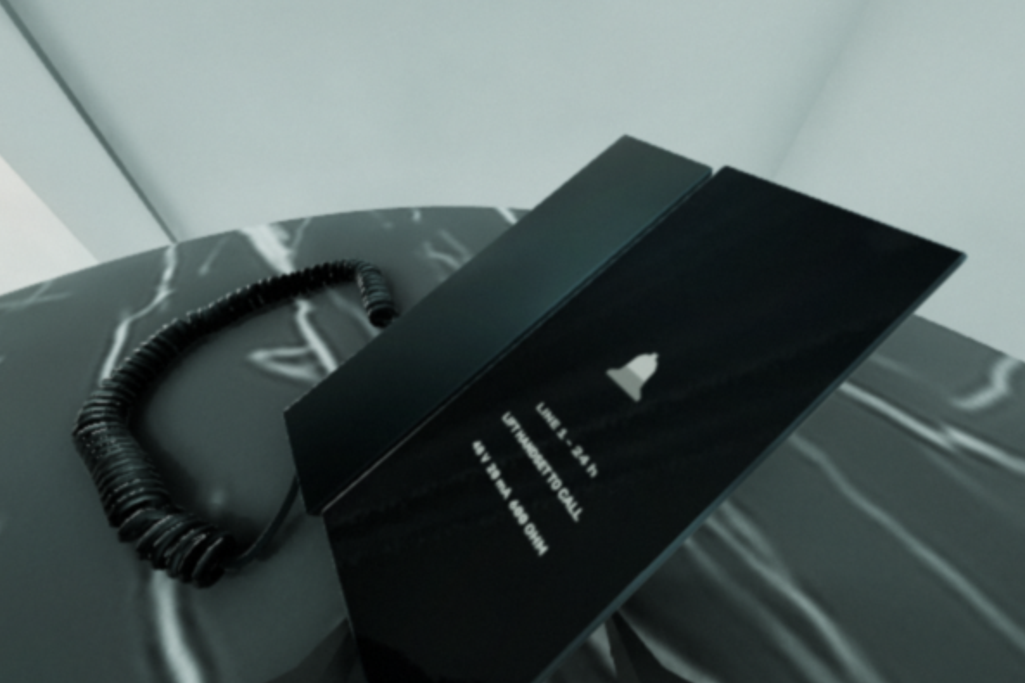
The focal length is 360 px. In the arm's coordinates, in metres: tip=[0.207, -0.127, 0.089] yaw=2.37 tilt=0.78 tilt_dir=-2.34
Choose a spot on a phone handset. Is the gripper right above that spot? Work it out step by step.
Phone handset: at (517, 280)
Spot straight below the gripper: (485, 601)
Error right in the picture ~ 0.012 m
Error up in the picture ~ 0.087 m
Picture right, in the arm's axes = (cos(yaw), sin(yaw)) = (cos(2.37), sin(2.37)) = (-0.717, 0.697)
Picture up, in the arm's axes = (-sin(yaw), cos(yaw)) = (-0.697, -0.717)
Move = error right * picture right + error up * picture up = 0.012 * (-0.717, 0.697) + 0.087 * (-0.697, -0.717) = (-0.069, -0.054) m
Goal = tip + move = (0.207, -0.127) + (-0.069, -0.054) = (0.138, -0.181) m
Distance to move = sqrt((-0.069)**2 + (-0.054)**2) = 0.088 m
Lined up (within 0.02 m)? 0.088 >= 0.02, so no
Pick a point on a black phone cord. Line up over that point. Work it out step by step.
Black phone cord: at (109, 471)
Spot straight below the gripper: (485, 601)
Error right in the picture ~ -0.147 m
Error up in the picture ~ 0.037 m
Picture right, in the arm's axes = (cos(yaw), sin(yaw)) = (cos(2.37), sin(2.37)) = (-0.717, 0.697)
Picture up, in the arm's axes = (-sin(yaw), cos(yaw)) = (-0.697, -0.717)
Move = error right * picture right + error up * picture up = -0.147 * (-0.717, 0.697) + 0.037 * (-0.697, -0.717) = (0.080, -0.129) m
Goal = tip + move = (0.207, -0.127) + (0.080, -0.129) = (0.287, -0.256) m
Distance to move = sqrt(0.080**2 + (-0.129)**2) = 0.152 m
Lined up before the move (within 0.02 m)? 0.152 >= 0.02, so no
